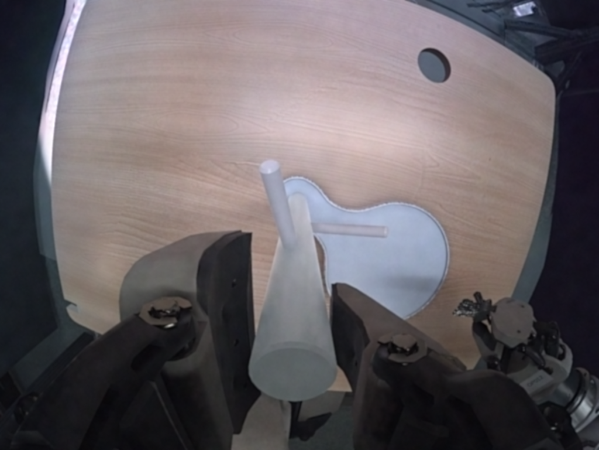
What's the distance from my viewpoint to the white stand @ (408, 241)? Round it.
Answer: 12 in
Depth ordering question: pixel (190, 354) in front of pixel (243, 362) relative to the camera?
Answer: yes
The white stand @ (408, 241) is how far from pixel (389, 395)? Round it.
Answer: 12 in
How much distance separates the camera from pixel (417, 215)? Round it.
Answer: 12 in
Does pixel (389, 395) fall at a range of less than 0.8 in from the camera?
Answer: no
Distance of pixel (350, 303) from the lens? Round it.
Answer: 3 in
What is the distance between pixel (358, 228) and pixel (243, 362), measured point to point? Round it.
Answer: 4 in
